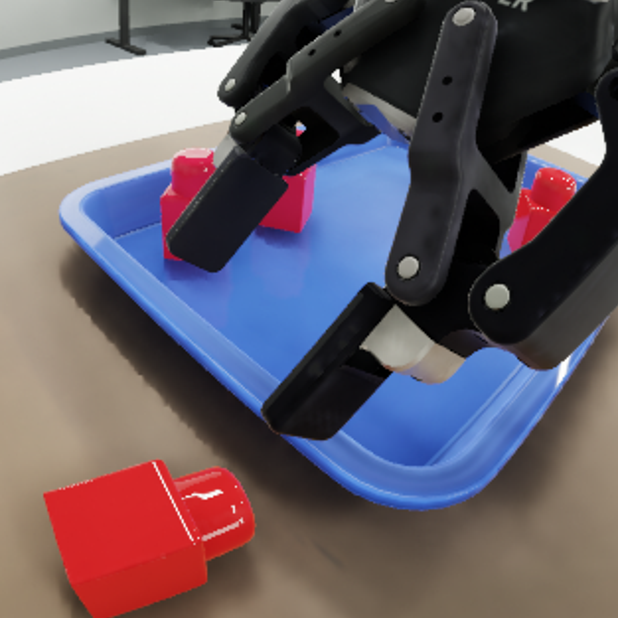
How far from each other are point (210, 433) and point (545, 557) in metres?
0.134

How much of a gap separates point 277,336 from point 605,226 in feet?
0.604

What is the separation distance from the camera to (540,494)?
19.0cm

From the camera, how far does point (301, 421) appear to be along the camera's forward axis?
11.3 cm

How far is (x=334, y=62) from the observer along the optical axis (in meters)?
0.127

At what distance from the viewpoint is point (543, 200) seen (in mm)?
293

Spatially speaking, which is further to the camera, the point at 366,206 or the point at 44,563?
the point at 366,206

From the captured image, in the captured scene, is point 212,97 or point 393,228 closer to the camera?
point 393,228

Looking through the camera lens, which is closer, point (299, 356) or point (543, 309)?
point (543, 309)

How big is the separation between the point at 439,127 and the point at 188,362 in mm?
167

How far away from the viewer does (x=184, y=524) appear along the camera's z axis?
0.451ft

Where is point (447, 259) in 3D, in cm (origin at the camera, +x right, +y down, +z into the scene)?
(2.5, -0.9, 9.6)

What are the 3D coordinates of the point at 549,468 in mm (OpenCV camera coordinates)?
(98, 67, 200)

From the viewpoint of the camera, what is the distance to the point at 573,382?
0.790 ft

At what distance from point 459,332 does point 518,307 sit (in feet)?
0.052

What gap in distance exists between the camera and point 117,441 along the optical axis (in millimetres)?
194

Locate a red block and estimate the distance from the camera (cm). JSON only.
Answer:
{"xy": [162, 522], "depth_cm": 13.7}

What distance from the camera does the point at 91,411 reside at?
0.667 ft
